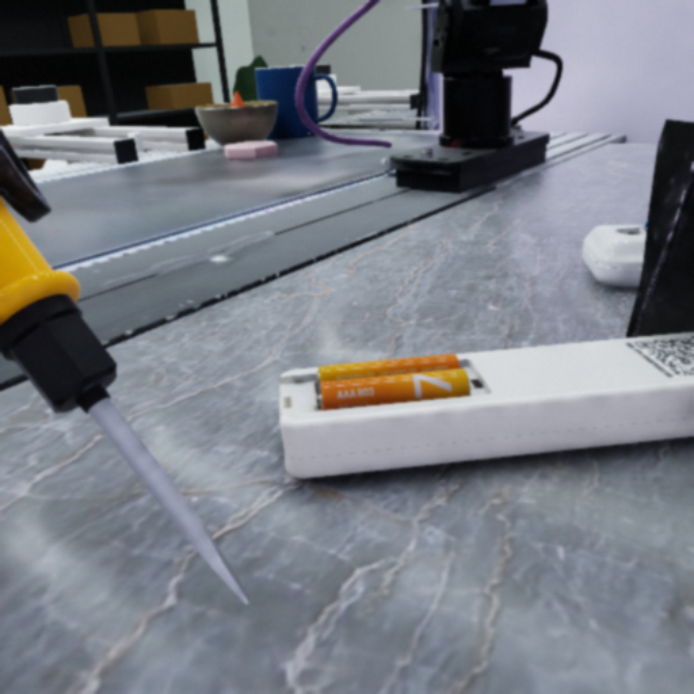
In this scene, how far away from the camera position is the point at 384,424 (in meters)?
0.17

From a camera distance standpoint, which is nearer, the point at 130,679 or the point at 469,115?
the point at 130,679

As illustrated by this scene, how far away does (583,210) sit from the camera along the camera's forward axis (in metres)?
0.46

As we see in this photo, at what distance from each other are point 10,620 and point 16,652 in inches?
0.42

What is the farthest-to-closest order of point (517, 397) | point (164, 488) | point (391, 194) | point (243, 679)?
1. point (391, 194)
2. point (517, 397)
3. point (243, 679)
4. point (164, 488)

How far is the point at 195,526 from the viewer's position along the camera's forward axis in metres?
0.10

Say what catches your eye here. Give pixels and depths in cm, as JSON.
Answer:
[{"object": "pink hexagonal block", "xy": [255, 151], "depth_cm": 76.8}, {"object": "white remote control", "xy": [513, 401], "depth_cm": 17.8}, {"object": "bowl", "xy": [217, 122], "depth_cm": 84.1}]

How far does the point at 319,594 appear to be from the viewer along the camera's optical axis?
0.14m

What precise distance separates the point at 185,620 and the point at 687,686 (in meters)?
0.10

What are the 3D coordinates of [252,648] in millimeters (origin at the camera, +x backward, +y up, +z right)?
(-132, -63, -20)

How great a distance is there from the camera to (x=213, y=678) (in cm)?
12.6

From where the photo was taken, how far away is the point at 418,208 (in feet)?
1.60

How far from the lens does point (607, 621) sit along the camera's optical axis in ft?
0.44

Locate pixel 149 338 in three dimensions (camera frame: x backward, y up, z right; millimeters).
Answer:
(-289, 4, -90)

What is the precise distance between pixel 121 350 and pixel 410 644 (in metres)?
0.20

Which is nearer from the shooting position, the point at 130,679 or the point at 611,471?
the point at 130,679

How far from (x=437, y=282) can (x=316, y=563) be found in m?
0.21

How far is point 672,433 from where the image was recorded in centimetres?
18.8
